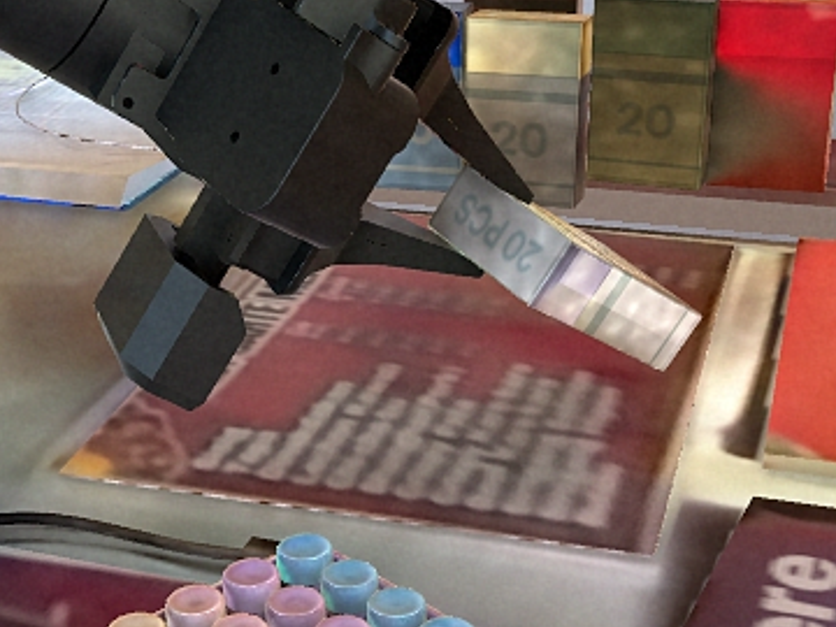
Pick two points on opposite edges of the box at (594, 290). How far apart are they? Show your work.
True size ≈ 10.0 cm
Opposite edges: (441, 201), (684, 343)
Size in the image = √((684 − 441)² + (343 − 201)²) = 281 px
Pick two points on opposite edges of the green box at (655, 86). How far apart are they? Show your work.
True size ≈ 5.6 cm
Opposite edges: (590, 81), (712, 91)
Size in the image = √((712 − 590)² + (91 − 81)²) = 122 px
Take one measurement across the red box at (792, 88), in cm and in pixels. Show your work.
True size ≈ 5.4 cm
Opposite edges: (713, 83), (835, 92)
Size in the image = √((835 − 713)² + (92 − 83)²) = 122 px
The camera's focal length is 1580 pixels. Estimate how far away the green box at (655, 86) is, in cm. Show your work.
Depth = focal length × true size / size in the image = 1580 × 5.6 / 122 = 72.5 cm
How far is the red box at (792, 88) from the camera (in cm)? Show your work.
Depth = focal length × true size / size in the image = 1580 × 5.4 / 122 = 69.9 cm
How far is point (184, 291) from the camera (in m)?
0.462
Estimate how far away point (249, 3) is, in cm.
41.3
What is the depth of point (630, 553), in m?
0.497
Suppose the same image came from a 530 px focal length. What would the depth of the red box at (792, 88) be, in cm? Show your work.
Depth = focal length × true size / size in the image = 530 × 5.4 / 122 = 23.5 cm
